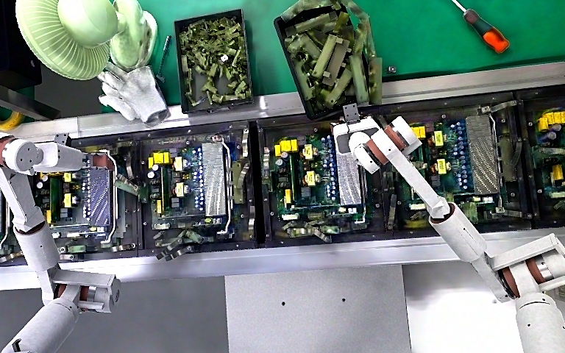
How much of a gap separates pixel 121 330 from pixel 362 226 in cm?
131.5

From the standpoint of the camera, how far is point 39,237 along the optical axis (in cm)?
80.3

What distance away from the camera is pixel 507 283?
80.6 centimetres

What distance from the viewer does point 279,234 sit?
3.683 feet

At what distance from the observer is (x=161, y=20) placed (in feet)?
4.01

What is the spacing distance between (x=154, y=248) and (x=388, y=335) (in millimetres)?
743

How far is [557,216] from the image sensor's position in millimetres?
1040

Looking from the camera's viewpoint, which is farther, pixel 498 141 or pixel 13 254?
pixel 13 254

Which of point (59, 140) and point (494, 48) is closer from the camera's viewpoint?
point (59, 140)

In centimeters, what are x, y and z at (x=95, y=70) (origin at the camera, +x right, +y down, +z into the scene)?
(-41.3, -23.3, 104.0)

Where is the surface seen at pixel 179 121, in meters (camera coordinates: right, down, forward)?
(-0.259, -0.137, 1.179)

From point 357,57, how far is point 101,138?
26.44 inches

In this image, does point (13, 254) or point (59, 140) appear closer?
point (59, 140)

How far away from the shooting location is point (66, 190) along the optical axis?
120.1 cm

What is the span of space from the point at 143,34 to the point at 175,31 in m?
0.09

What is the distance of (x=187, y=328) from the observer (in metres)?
1.90

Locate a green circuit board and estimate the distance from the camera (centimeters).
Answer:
[204,178], 112.7 centimeters

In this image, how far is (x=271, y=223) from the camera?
112.9 cm

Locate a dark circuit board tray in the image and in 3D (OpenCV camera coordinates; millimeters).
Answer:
(197,240), at (-199, 149, 1102)
